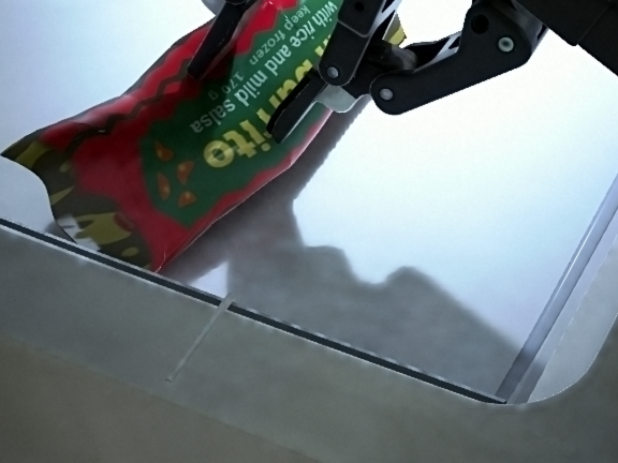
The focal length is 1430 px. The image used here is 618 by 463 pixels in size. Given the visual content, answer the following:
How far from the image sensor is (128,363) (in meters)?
0.318

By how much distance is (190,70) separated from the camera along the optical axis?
0.498 metres

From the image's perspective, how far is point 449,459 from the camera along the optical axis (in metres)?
0.289

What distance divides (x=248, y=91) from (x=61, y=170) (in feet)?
0.238

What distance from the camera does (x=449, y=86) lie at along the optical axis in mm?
452

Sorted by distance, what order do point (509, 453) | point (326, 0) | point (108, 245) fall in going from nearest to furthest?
point (509, 453)
point (108, 245)
point (326, 0)

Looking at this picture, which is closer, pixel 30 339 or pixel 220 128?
pixel 30 339

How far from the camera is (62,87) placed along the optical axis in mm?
569

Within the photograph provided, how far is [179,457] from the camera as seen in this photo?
0.327 metres

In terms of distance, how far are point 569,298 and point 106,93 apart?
205 mm

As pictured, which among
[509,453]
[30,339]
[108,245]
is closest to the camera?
[509,453]

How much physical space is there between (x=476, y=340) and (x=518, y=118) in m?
0.105

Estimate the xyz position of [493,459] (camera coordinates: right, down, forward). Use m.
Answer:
(0.037, 0.046, 0.286)

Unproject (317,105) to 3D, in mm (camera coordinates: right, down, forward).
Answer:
(3, -45, 512)

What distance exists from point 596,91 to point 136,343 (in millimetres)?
268

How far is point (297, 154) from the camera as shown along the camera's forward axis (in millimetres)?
510

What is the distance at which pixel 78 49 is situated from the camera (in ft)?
1.917

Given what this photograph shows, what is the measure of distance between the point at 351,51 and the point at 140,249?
10.0cm

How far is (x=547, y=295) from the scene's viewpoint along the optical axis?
47.0cm

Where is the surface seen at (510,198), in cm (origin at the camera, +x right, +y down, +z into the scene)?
(7.1, -1.1, 50.1)

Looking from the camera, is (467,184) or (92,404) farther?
(467,184)

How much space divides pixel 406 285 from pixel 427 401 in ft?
0.591

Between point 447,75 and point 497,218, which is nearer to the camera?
point 447,75
